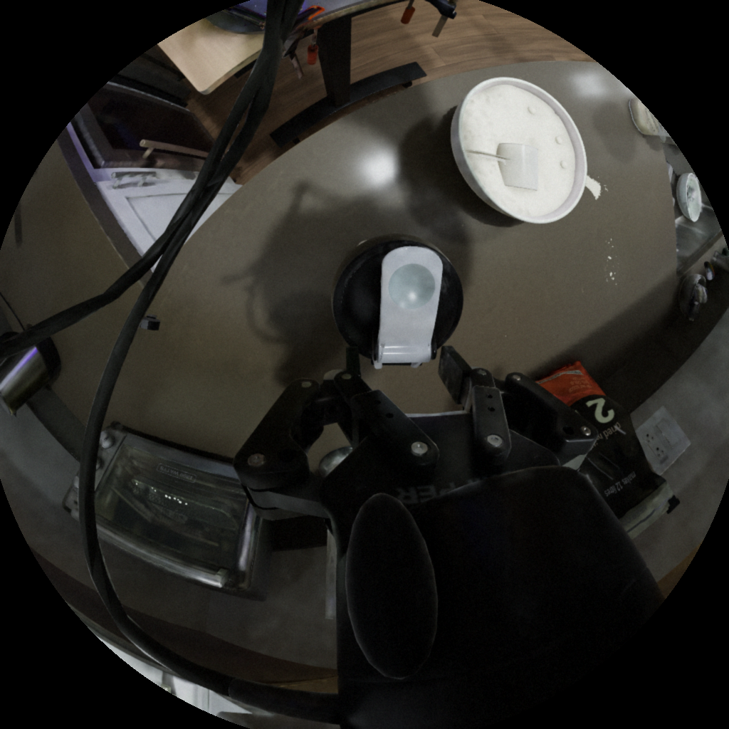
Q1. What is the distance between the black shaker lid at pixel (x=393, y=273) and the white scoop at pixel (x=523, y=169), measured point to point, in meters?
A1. 0.201 m

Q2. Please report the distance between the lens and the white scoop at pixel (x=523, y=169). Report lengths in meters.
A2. 0.172 m

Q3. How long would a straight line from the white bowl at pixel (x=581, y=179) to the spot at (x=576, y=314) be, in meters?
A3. 0.235 m

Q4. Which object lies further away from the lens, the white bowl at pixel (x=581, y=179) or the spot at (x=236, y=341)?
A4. The spot at (x=236, y=341)

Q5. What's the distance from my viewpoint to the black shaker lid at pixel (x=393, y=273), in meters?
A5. 0.134 m

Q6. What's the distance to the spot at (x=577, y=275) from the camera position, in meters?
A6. 0.296 m

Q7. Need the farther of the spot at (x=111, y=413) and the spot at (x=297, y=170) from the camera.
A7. The spot at (x=111, y=413)

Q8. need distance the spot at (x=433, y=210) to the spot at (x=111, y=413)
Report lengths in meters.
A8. 0.774 m

